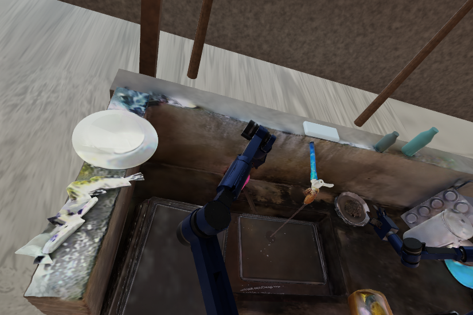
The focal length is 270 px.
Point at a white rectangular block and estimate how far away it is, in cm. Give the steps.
Location: (327, 133)
Edges: (303, 127), (338, 135)
Size in the image = sqrt((338 - 303)^2 + (135 - 127)^2) = 36 px
Physical size ≈ 16.8 cm
Depth = focal length * physical size / size in the image = 270 * 16.8 / 36 = 126.0 cm
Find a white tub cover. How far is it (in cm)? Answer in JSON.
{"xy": [121, 145], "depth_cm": 80.0}
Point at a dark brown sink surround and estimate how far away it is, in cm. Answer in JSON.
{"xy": [333, 254], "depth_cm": 136.4}
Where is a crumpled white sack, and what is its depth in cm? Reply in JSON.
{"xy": [71, 219], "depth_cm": 64.0}
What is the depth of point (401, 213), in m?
1.649
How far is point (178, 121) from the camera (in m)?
1.091
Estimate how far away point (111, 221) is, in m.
0.720
